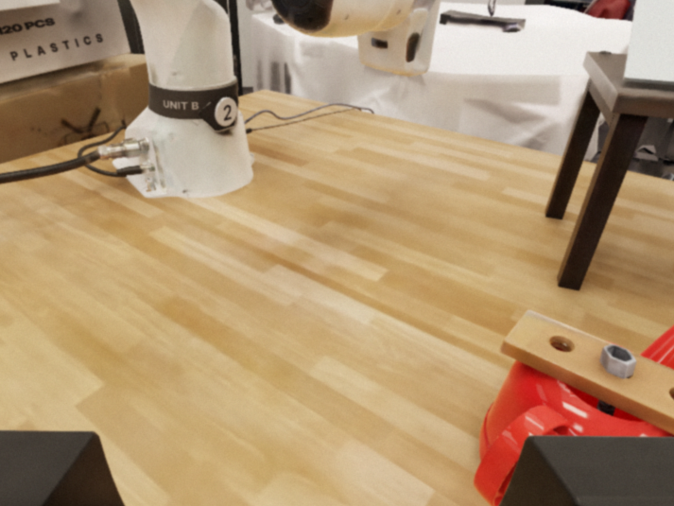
From the camera's viewpoint, the farther of the grey screw at (612, 354) and the small dark table at (630, 106) is the small dark table.
Looking through the camera, the point at (148, 462) is about 12.1 inches away.
Between the point at (434, 447) and the point at (243, 202), the one that comes first in depth is the point at (434, 447).
The point at (514, 455) has a depth from the camera of 9.4 inches.
